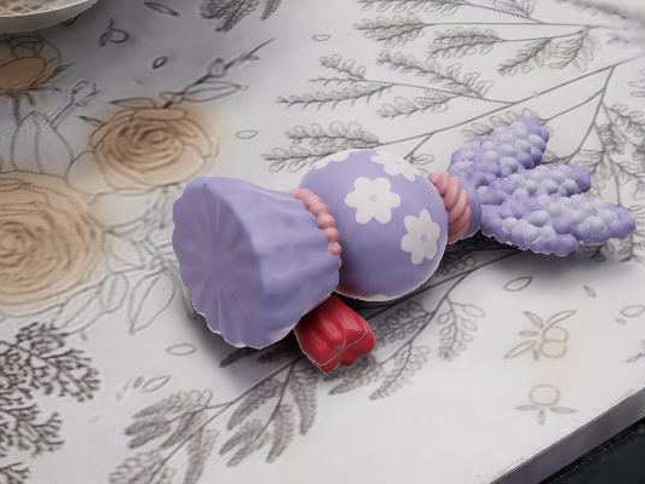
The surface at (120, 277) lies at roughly 487 millimeters from the camera.
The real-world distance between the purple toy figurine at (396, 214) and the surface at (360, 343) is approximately 26 millimeters.
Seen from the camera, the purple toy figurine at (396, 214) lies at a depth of 466 millimeters.
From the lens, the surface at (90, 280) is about 486 millimeters away.
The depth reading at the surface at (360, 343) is 469 millimeters.
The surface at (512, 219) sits 486 millimeters from the camera.
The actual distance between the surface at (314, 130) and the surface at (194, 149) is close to 27 millimeters.
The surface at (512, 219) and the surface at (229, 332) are 65 millimeters apart.
